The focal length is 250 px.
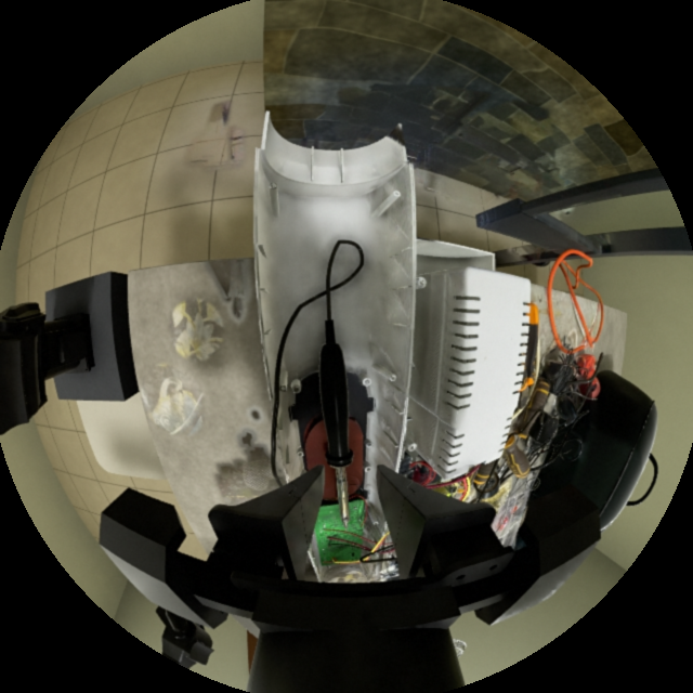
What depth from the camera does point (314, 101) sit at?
493 mm

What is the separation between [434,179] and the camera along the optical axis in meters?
0.968

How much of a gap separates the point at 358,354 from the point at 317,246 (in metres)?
0.107

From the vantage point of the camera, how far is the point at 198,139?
2.259ft

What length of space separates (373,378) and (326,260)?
11.6 centimetres

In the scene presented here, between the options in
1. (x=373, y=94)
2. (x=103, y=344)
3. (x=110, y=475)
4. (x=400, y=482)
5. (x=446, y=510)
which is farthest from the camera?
(x=110, y=475)

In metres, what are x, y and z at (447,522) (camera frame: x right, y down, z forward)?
(0.034, 0.059, 0.063)

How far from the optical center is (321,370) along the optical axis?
19.9cm

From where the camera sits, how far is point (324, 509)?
0.227 m

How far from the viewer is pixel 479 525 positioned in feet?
0.208

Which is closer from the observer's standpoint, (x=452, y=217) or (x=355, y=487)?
(x=355, y=487)

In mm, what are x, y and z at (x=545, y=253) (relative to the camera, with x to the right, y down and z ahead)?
(375, -175, 339)

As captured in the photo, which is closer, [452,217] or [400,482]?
[400,482]

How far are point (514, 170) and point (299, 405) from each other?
1339 millimetres

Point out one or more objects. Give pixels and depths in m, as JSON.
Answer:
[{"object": "soldering iron", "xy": [337, 376], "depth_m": 0.195}]

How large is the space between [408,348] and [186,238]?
99.9cm

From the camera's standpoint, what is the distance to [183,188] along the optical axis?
726 millimetres

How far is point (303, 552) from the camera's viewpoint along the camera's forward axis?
0.266 ft
